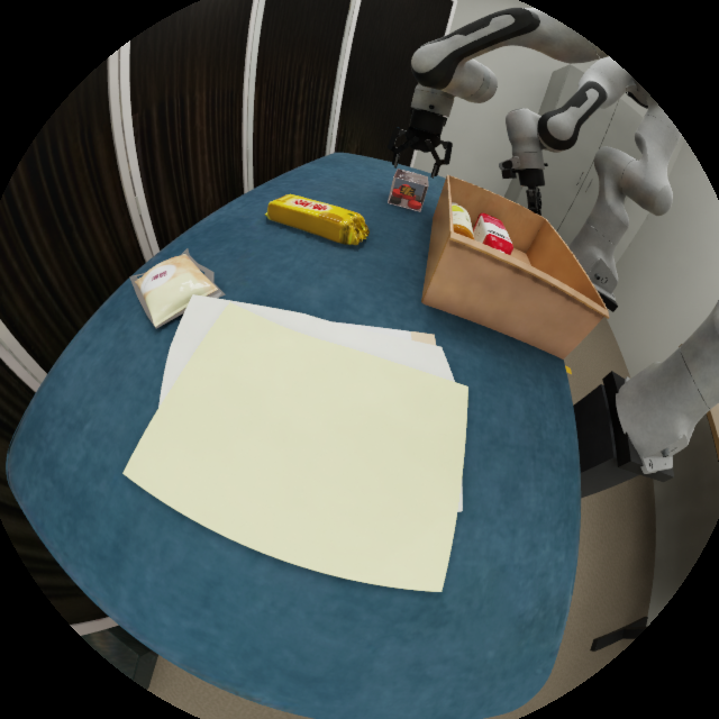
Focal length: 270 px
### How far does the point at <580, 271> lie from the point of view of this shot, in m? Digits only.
0.334

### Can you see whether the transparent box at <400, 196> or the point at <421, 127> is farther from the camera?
transparent box at <400, 196>

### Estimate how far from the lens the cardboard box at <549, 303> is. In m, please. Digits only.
0.292

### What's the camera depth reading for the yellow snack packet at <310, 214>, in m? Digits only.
0.399

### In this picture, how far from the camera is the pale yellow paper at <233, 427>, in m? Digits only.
0.217

